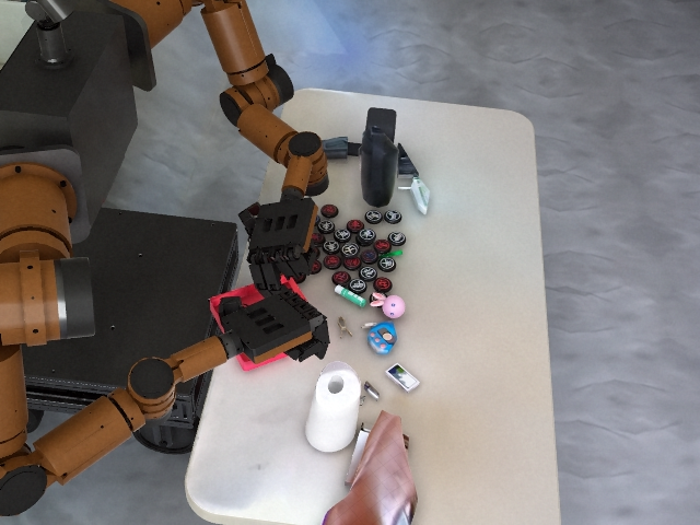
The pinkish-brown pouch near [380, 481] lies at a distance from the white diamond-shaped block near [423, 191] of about eighty-seven centimetres.
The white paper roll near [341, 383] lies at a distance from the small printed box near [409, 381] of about twenty centimetres.
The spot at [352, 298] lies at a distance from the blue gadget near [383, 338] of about thirteen centimetres.
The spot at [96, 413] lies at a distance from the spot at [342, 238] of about eighty-five centimetres.
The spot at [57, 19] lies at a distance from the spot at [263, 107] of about sixty-six centimetres.
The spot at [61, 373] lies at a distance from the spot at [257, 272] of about forty-nine centimetres.
